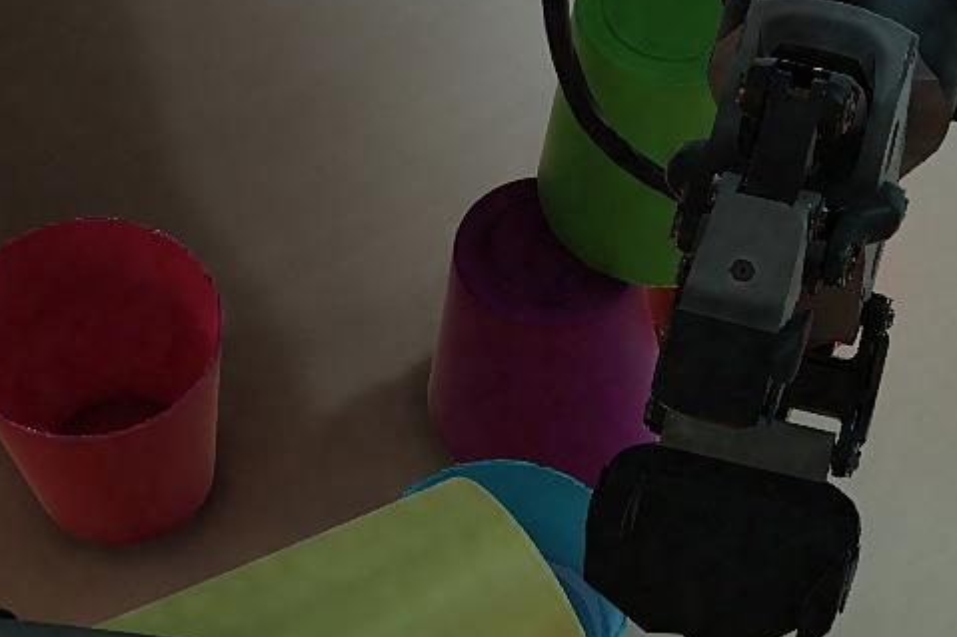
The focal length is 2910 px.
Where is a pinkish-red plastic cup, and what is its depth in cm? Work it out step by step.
Position in the image: (90, 304)
Endpoints: (23, 233), (201, 504)
Span in the image = √((201 - 23)² + (504 - 233)²) = 324 px
Actual span ≈ 9.6 cm
Depth = focal length × actual span / span in the image = 2910 × 9.6 / 324 = 86.2 cm
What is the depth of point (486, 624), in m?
0.561
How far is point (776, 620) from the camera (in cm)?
64.2
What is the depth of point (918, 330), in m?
0.944
